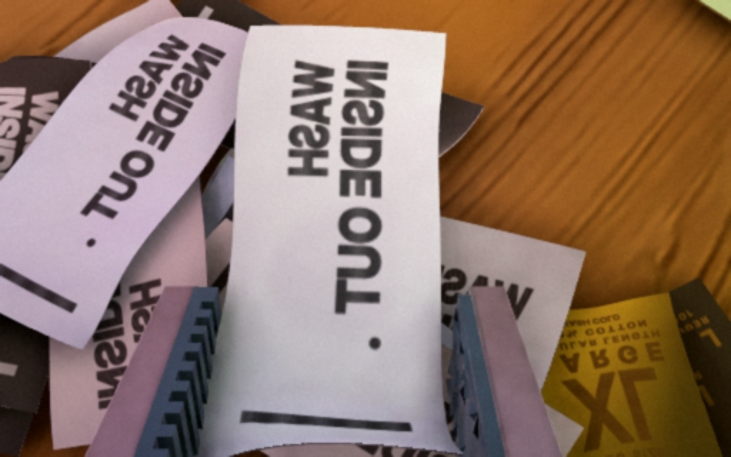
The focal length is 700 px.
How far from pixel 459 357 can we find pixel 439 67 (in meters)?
0.059

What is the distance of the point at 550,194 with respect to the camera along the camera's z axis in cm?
18.2

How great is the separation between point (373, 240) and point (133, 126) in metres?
0.079

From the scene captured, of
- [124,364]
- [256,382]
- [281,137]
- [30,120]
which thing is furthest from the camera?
[30,120]

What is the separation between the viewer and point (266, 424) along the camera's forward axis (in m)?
0.105

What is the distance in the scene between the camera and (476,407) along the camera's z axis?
9.6 centimetres

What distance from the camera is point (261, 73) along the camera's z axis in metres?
0.136

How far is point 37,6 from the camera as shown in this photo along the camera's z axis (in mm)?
199

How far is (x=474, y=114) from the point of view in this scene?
0.182m

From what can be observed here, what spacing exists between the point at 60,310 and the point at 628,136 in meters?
0.148

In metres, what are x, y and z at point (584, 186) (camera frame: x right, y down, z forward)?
(0.057, -0.011, 0.183)

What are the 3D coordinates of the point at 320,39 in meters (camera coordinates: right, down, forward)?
(-0.009, -0.038, 0.140)

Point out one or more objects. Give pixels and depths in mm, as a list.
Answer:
- white tag [369,342]: 117 mm

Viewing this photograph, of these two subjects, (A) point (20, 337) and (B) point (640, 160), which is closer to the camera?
(A) point (20, 337)

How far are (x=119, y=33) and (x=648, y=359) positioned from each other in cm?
16.0

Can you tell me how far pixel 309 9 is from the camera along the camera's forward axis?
7.87 inches

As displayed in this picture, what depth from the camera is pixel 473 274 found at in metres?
0.153

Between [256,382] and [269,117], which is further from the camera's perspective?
[269,117]
